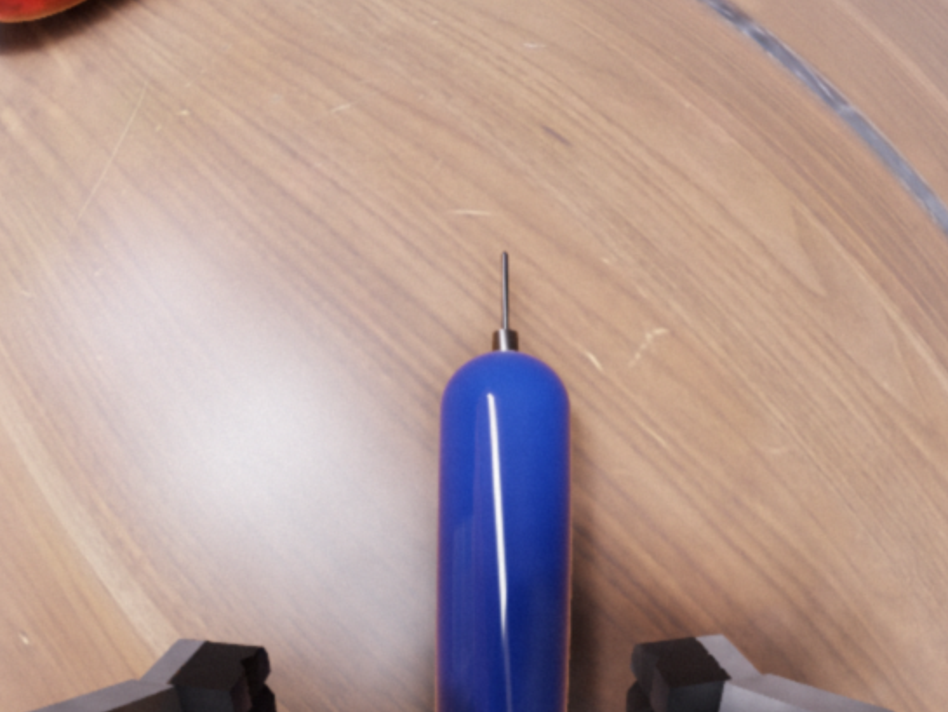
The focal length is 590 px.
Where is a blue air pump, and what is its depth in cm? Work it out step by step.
Pixel: (487, 476)
Opposite edges: (436, 584), (570, 586)
Size in pixels = √((570 - 436)² + (586 - 584)²) = 134 px
True size ≈ 3.4 cm
Distance from the camera = focal length · true size / size in pixels = 590 · 3.4 / 134 = 15.0 cm
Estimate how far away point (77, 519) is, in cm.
16.8
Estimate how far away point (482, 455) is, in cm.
14.2
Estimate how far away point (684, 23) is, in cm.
21.0
